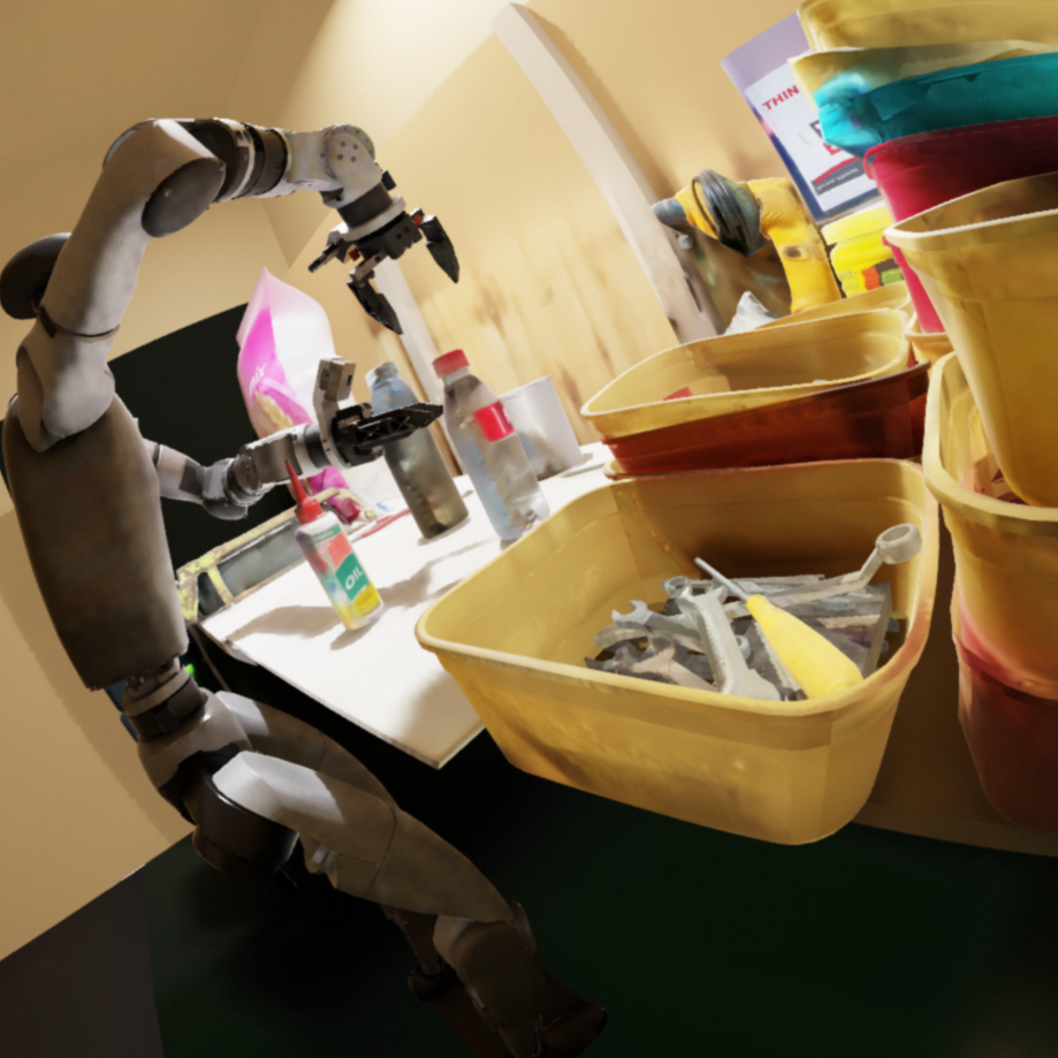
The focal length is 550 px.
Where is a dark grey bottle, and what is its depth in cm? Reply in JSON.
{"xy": [429, 504], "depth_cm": 70.2}
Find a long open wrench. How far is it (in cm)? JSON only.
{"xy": [718, 629], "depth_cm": 22.7}
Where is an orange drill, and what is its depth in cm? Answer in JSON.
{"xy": [805, 253], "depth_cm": 50.0}
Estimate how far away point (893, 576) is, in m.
0.217
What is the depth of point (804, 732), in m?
0.117
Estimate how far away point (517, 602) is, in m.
0.284
